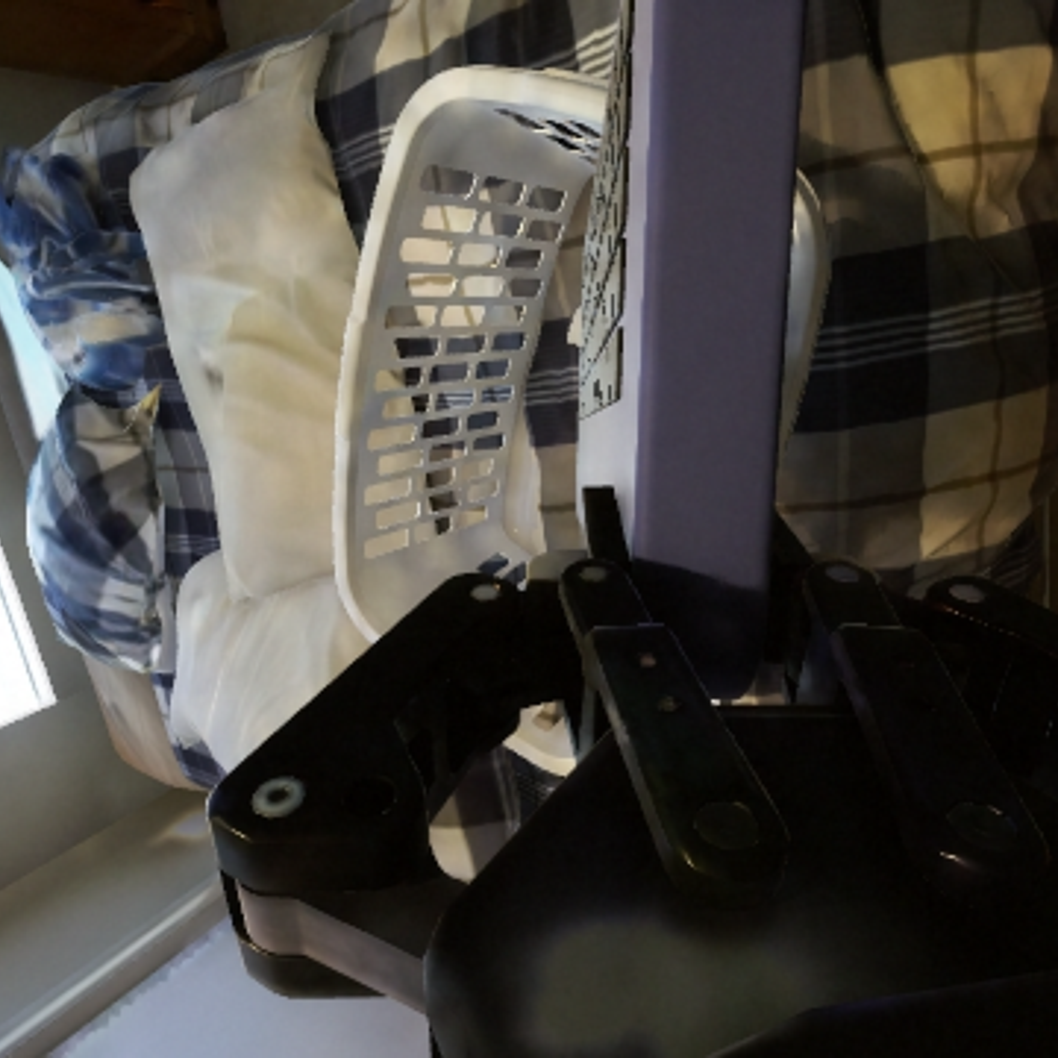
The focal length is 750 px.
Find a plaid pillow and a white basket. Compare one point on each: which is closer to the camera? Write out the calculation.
Plaid pillow: at (101, 477), depth ≈ 141.4 cm
White basket: at (433, 124), depth ≈ 62.1 cm
Compare the depths: 62.1 < 141.4
Answer: white basket
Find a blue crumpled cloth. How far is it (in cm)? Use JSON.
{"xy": [86, 307], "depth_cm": 140.1}
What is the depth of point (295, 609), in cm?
111.7
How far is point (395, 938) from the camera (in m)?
0.076
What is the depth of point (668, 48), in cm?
12.2
